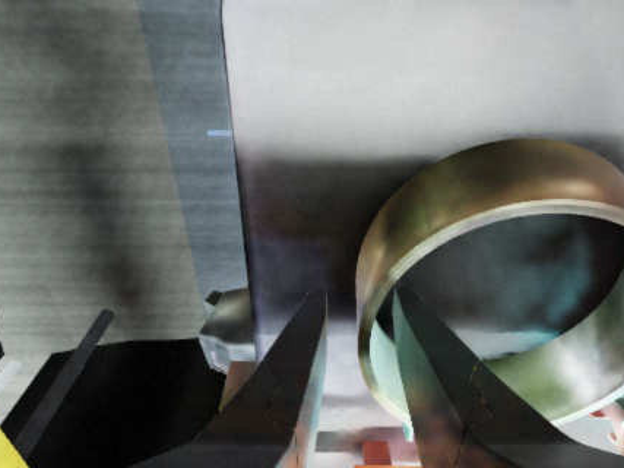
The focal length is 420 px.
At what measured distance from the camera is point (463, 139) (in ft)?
0.33

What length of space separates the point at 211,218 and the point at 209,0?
505mm

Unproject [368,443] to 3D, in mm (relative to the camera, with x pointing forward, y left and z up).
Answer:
(168, -23, -85)

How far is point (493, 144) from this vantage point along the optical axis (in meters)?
0.10

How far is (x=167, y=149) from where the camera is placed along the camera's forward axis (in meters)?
1.00

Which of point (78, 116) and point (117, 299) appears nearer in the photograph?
point (78, 116)

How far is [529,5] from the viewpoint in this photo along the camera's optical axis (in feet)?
0.27

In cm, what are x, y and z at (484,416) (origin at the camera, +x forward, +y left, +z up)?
(7.1, -3.0, -3.2)

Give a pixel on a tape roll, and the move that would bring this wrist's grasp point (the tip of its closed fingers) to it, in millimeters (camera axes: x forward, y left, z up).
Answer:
[614, 347], offset (-4, -74, -14)

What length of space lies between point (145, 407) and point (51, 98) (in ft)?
2.62

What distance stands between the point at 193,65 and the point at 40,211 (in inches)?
22.97

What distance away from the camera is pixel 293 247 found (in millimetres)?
118

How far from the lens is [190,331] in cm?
133.3

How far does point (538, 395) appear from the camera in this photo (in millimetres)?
126

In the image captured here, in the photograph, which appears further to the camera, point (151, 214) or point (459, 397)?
point (151, 214)

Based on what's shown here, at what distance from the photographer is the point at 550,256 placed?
0.12m

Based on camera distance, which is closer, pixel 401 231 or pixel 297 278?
pixel 401 231

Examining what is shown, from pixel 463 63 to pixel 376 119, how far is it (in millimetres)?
22
